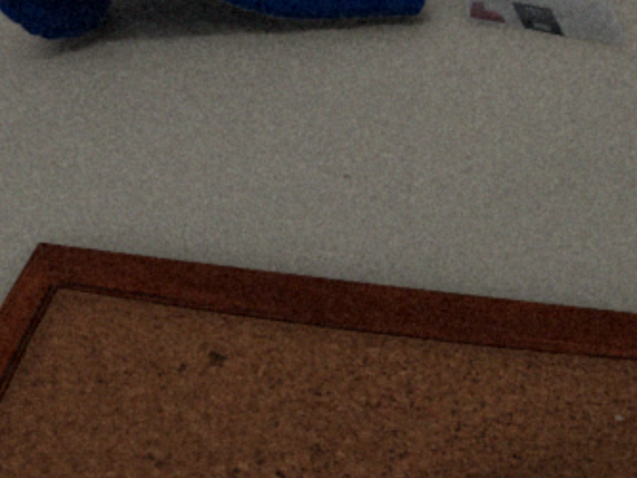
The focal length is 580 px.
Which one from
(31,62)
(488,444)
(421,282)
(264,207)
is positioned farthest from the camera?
(31,62)

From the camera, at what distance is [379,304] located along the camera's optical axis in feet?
0.589

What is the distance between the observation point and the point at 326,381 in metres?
0.164

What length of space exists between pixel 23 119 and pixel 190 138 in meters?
0.109

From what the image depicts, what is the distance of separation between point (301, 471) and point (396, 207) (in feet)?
0.397

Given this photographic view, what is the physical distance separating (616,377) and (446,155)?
5.13 inches

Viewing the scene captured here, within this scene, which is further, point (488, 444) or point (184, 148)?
point (184, 148)

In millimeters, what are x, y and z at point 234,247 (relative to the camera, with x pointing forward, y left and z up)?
(220, 32, -3)

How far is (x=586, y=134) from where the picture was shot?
26.7cm

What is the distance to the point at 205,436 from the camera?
15.3 centimetres

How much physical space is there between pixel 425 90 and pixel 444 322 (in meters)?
0.159

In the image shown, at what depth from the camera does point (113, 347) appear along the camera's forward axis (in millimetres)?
174

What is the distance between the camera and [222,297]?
184 millimetres

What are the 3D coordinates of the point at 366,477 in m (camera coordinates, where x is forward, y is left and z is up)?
(0.143, -0.012, -0.063)

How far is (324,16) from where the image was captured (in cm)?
33.4

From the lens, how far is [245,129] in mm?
273

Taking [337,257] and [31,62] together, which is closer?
[337,257]

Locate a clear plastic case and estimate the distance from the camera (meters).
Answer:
(538, 2), 0.359 meters
